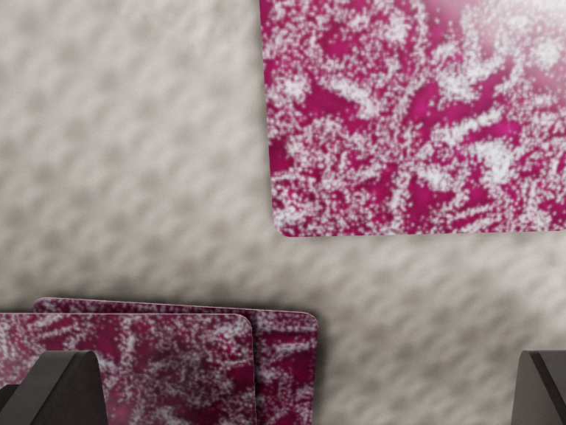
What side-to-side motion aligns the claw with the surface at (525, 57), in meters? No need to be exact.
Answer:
right by 0.04 m
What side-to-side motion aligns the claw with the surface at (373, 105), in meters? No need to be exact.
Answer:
right by 0.01 m
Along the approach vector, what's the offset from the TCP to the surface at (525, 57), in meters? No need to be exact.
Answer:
0.02 m
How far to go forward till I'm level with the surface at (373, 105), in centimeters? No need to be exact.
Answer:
2 cm
